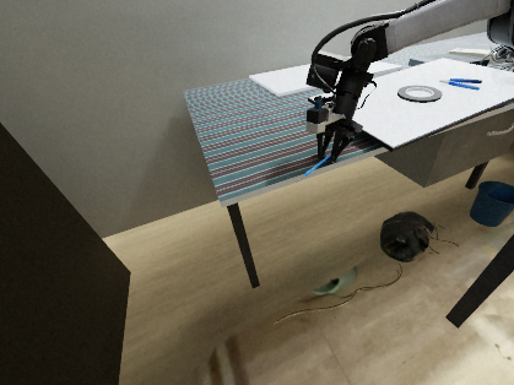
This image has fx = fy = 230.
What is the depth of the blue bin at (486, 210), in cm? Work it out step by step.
True size ≈ 26.0 cm
Opposite edges: (490, 226), (505, 183)
Apparent size = sqrt((505 - 490)^2 + (226 - 183)^2) = 46 px
Distance = focal length * true size / apparent size = 230 * 26.0 / 46 = 130.0 cm
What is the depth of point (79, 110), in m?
1.120
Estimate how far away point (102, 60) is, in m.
1.057
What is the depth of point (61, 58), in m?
1.000
